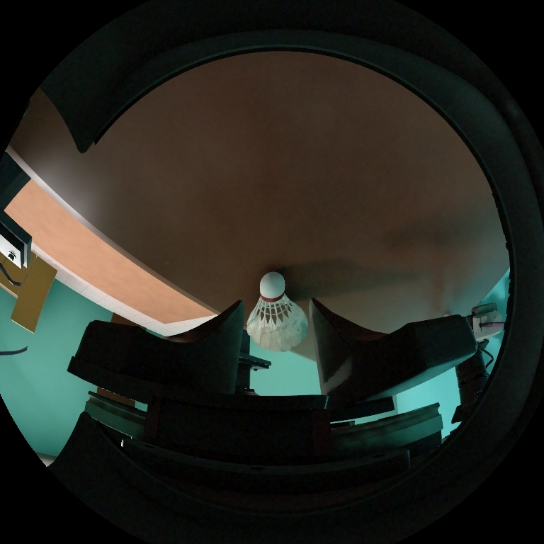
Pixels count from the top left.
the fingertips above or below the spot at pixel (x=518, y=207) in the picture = Below.
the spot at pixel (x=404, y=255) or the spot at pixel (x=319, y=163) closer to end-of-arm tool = The spot at pixel (x=319, y=163).
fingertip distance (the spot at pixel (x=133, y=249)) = 5.2 inches.
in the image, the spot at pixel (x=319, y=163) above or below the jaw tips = Above.
